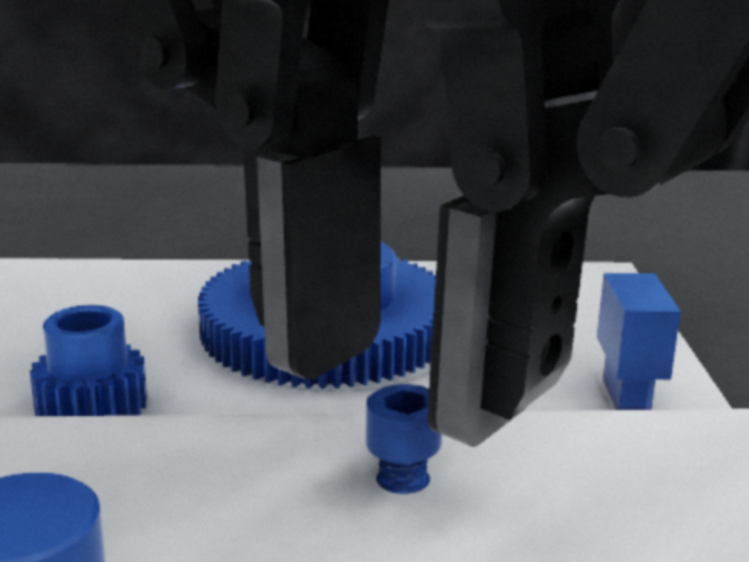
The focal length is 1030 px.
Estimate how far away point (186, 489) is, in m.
0.17
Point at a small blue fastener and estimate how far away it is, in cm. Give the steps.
Location: (407, 435)
Opposite edges: (387, 387), (419, 491)
Span in the image = sqrt((419 - 387)^2 + (491 - 387)^2) = 109 px
True span ≈ 1.8 cm
Depth = focal length * true span / span in the image = 1030 * 1.8 / 109 = 17.0 cm
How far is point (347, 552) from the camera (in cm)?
15.8
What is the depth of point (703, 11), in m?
0.11
